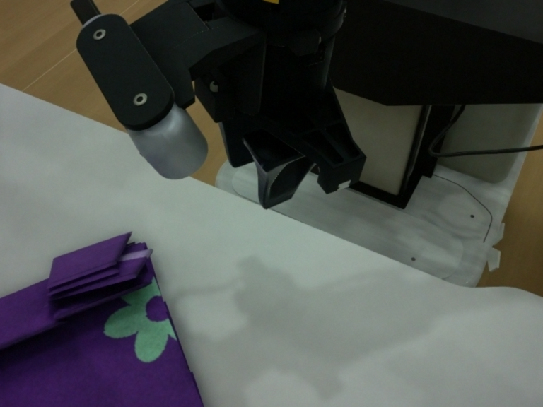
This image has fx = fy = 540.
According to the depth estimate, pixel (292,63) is 253 millimetres from the camera.
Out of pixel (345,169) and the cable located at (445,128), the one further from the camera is the cable located at (445,128).
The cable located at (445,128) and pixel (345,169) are 451 millimetres apart.
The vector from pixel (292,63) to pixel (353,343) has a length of 311 millimetres.
